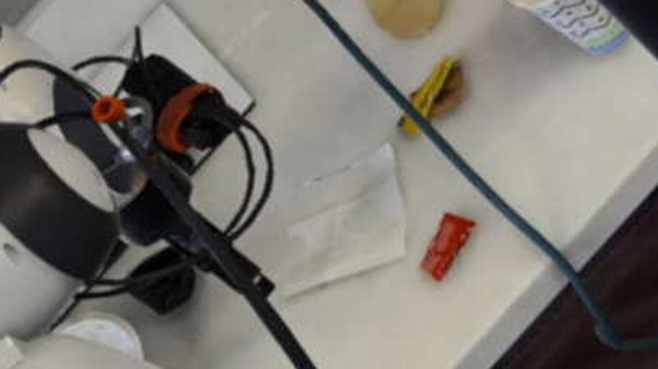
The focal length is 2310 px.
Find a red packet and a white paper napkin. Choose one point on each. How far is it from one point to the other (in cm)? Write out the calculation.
Red packet: at (450, 225), depth ≈ 196.0 cm
White paper napkin: at (327, 228), depth ≈ 205.1 cm
Gap across the image ≈ 11.0 cm
Depth gap = 205.1 - 196.0 = 9.1 cm
Total distance = √(gap across the image² + depth gap²) = √(11.0² + 9.1²) = 14.3 cm
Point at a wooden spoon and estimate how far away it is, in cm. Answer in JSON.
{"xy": [413, 17], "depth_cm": 210.8}
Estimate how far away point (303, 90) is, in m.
2.15
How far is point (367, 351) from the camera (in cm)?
196.3
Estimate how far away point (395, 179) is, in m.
2.02
